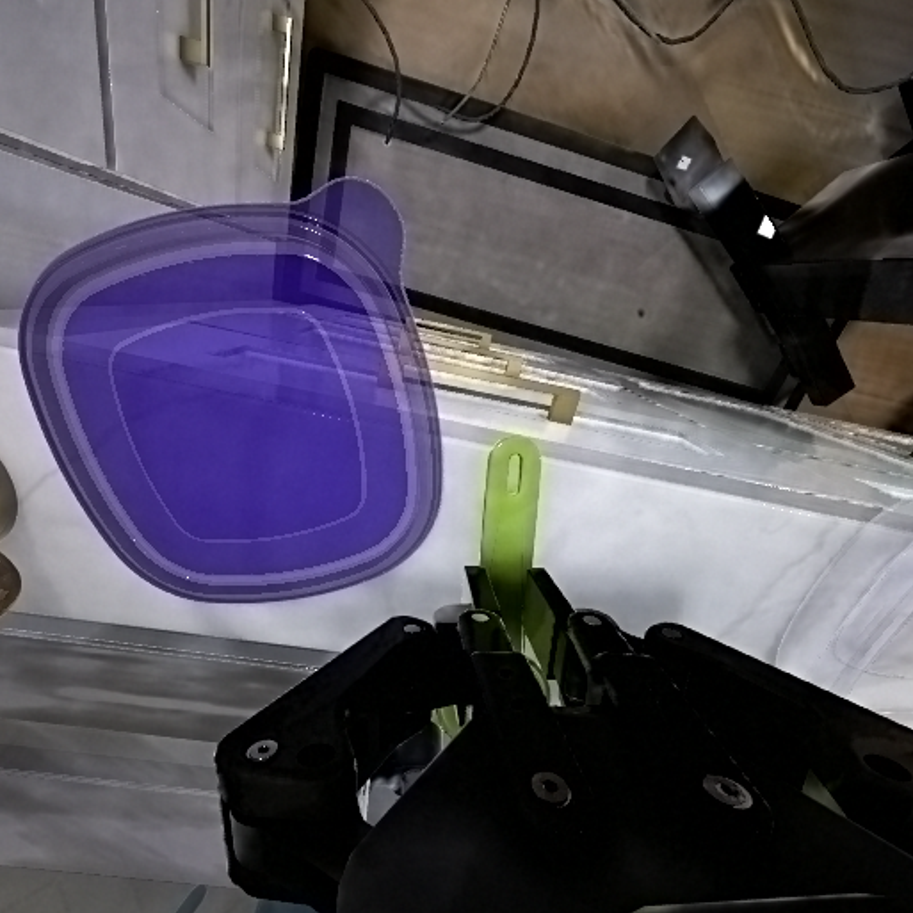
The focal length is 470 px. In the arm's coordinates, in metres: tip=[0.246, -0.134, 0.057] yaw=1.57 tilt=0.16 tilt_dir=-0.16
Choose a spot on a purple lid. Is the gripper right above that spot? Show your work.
Purple lid: pixel (226, 339)
Spot straight below the gripper: (481, 512)
Gap right in the image ≈ -0.114 m
Gap up in the image ≈ 0.076 m
Image right, in the arm's axes = (cos(yaw), sin(yaw)) = (cos(1.57), sin(1.57)) = (0.001, 1.000)
Image up, in the arm's axes = (-sin(yaw), cos(yaw)) = (-1.000, 0.001)
Move = gap right × image right + gap up × image up = -0.114 × (0.001, 1.000) + 0.076 × (-1.000, 0.001) = (-0.076, -0.114) m
Goal = tip + move = (0.246, -0.134) + (-0.076, -0.114) = (0.170, -0.248) m
Length of the move = √((-0.076)² + (-0.114)²) = 0.137 m
Lined up (within 0.02 m)? 0.137 ≥ 0.02, so no
